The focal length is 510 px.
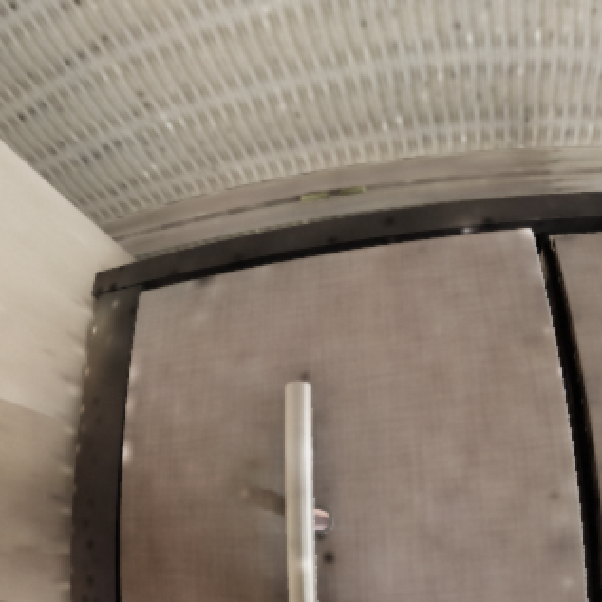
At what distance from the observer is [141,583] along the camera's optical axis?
19.5cm

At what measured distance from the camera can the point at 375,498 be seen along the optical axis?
0.179m

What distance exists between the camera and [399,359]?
200 millimetres

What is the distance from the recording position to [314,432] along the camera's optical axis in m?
0.199

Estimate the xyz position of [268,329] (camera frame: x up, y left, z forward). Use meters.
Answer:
(-0.013, 0.015, 0.228)

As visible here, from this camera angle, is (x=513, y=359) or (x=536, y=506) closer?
(x=536, y=506)

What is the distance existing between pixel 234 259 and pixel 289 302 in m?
0.044

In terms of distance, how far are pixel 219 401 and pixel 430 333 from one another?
0.097 m

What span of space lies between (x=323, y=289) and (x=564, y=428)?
4.68 inches

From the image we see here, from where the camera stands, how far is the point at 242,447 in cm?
20.7

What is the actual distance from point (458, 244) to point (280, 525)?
0.142m

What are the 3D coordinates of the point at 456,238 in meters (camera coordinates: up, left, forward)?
(0.029, -0.068, 0.217)

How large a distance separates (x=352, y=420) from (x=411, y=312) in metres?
0.052

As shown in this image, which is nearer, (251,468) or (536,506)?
(536,506)

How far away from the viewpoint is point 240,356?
0.746 ft

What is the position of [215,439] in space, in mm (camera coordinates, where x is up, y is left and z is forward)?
(-59, 38, 213)

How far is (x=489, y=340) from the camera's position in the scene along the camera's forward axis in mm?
191

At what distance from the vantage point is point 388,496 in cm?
17.7

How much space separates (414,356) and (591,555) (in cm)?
10.7

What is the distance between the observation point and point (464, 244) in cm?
21.5
